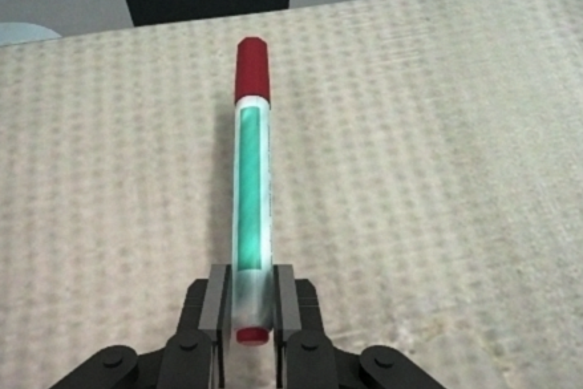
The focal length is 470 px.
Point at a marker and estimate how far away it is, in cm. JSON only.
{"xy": [254, 278], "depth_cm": 16.3}
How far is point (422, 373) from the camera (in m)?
0.112
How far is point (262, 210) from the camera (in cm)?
17.6
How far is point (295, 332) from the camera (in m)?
0.125
